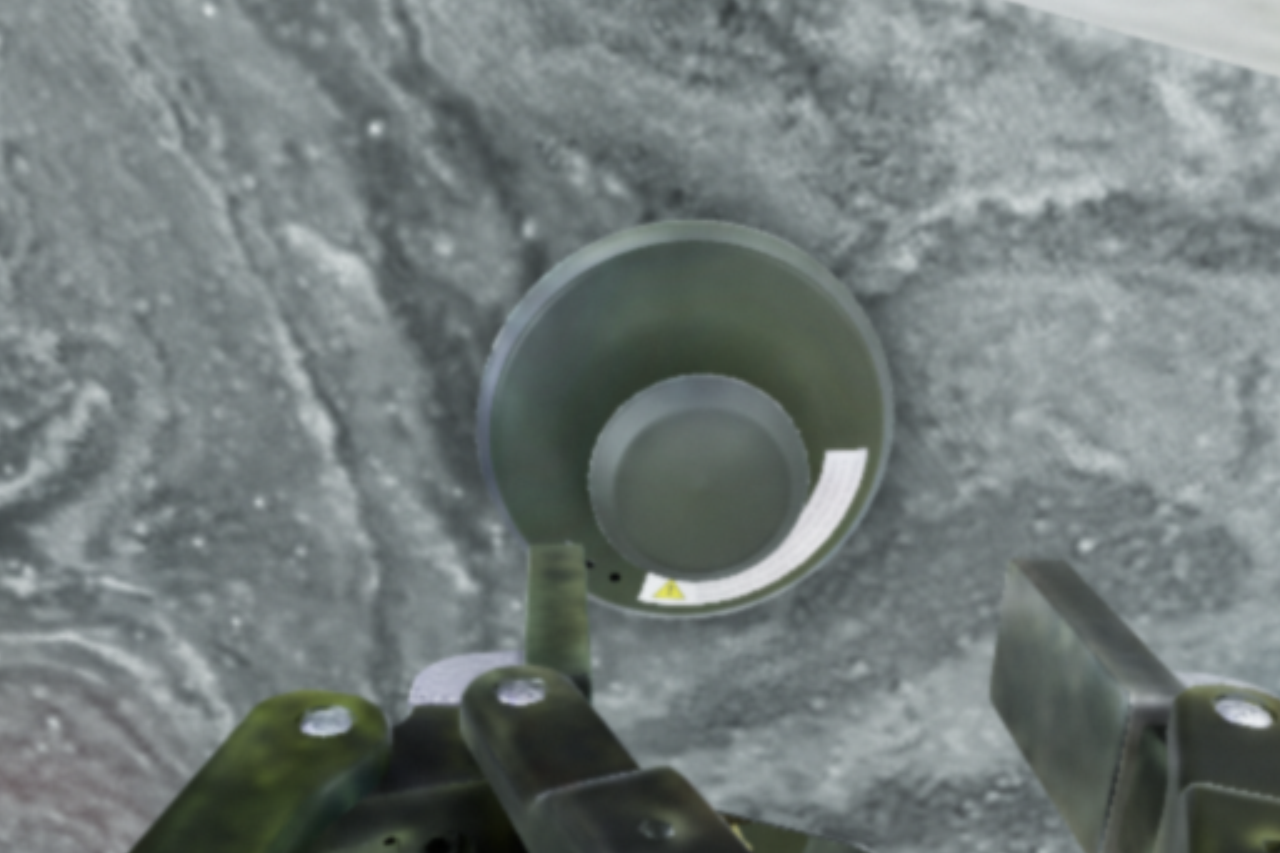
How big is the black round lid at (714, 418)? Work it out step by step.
True size ≈ 7.9 cm
Endpoints: (477, 418), (891, 418)
Size in the image = 891 - 477 = 414 px
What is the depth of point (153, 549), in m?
0.273
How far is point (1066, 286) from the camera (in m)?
0.246
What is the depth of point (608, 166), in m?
0.241
